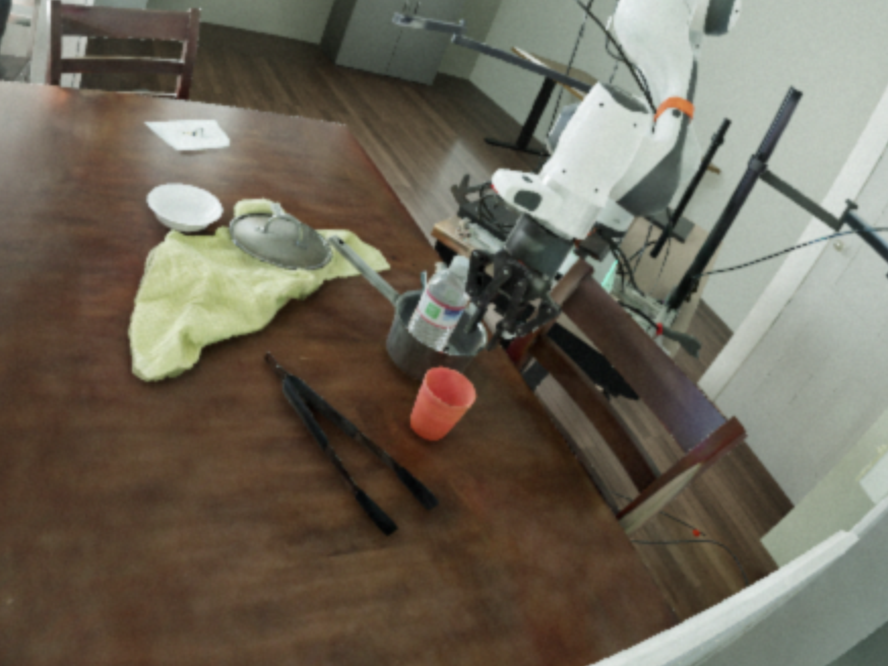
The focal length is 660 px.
Q: Okay, and how long is the orange cup at pixel (x=425, y=423)?
(A) 5cm (B) 15cm (C) 7cm (D) 10cm
A: D
Q: Jaw opening for the orange cup at pixel (x=425, y=423)?
(A) 4cm (B) 3cm (C) 7cm (D) 2cm
A: C
Q: Say the depth of the orange cup at pixel (x=425, y=423).
(A) 88cm (B) 46cm
A: A
Q: What's the camera's distance to the clear water bottle at pixel (x=433, y=329)?
(A) 95cm (B) 52cm
A: A
Q: which is deeper the green towel or the steel pot lid
(A) the steel pot lid (B) the green towel
A: A
